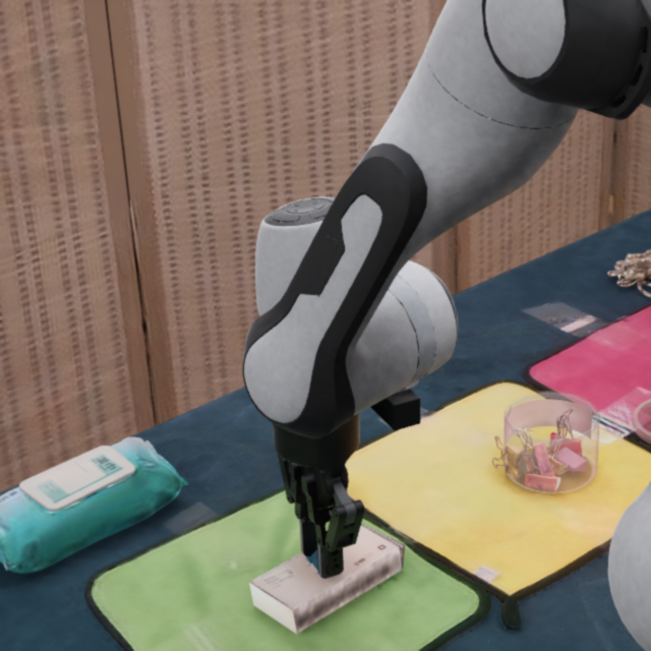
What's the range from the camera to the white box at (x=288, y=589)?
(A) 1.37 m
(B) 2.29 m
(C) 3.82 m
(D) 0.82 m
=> (A)
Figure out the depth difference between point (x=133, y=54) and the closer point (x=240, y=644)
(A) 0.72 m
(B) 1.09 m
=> (A)
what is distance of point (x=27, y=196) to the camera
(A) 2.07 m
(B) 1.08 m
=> (A)
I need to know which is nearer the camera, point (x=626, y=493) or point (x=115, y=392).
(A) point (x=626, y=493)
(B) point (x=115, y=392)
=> (A)
